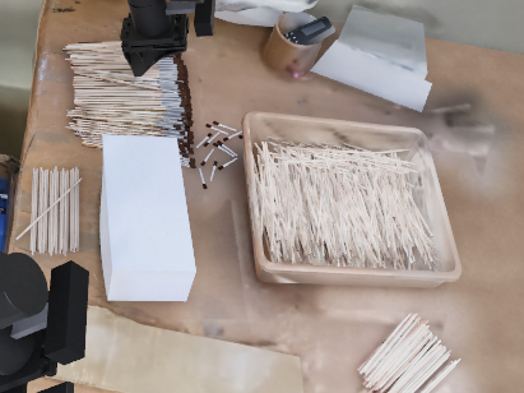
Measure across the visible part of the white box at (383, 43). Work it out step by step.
Actual span ≈ 15.3 cm
Edges: (366, 91), (394, 15)
Apparent span = √((394 − 366)² + (91 − 15)²) = 81 px
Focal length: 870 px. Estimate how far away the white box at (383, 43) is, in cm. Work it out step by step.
Distance = focal length × actual span ÷ apparent span = 870 × 15.3 ÷ 81 = 164.3 cm
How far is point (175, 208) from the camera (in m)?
1.228
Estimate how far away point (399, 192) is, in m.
1.426
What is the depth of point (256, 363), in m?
1.218
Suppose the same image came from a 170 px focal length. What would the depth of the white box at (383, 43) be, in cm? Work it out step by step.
Distance = focal length × actual span ÷ apparent span = 170 × 15.3 ÷ 81 = 32.1 cm
